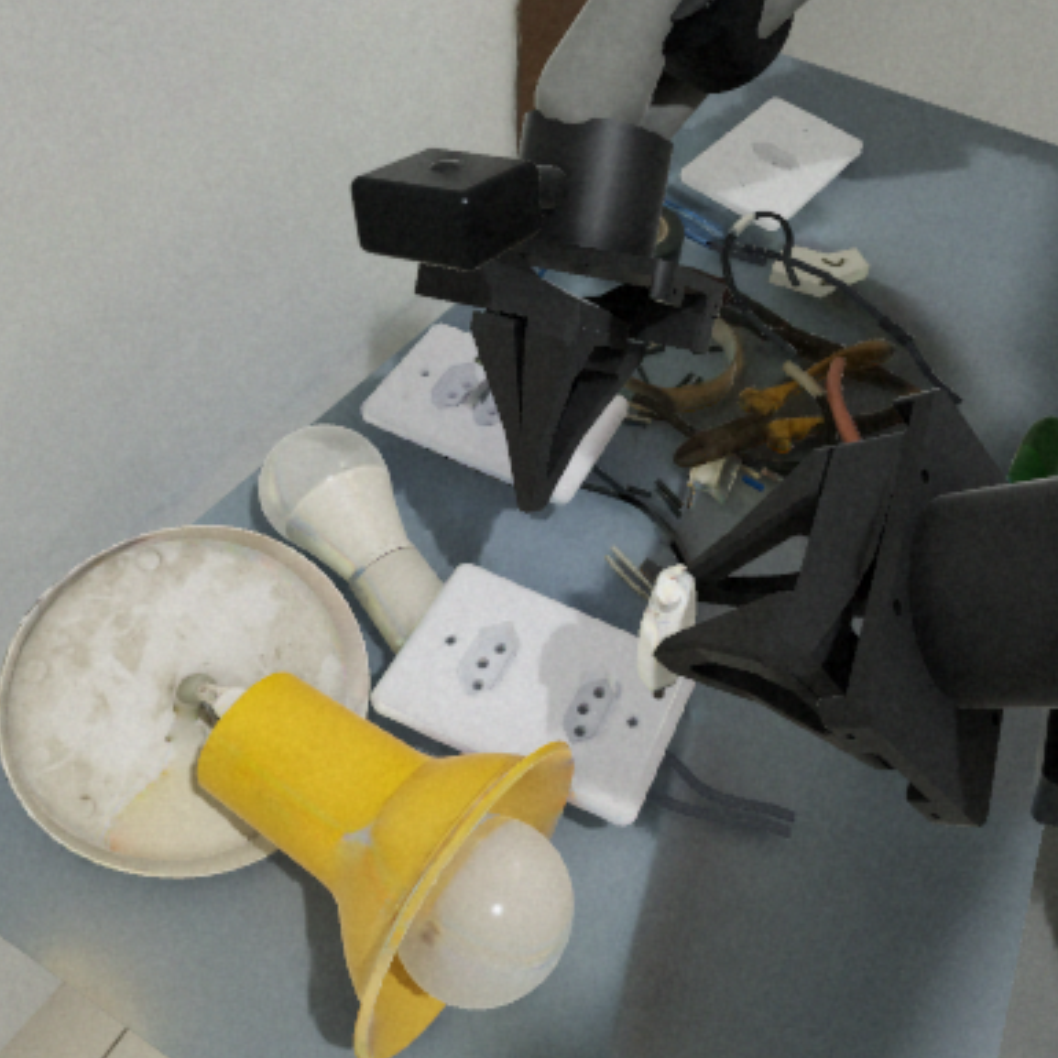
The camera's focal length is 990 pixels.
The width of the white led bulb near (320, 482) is 56 millimeters.
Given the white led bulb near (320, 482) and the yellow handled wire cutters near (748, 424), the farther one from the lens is the yellow handled wire cutters.
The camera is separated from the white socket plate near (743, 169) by 683 millimeters.
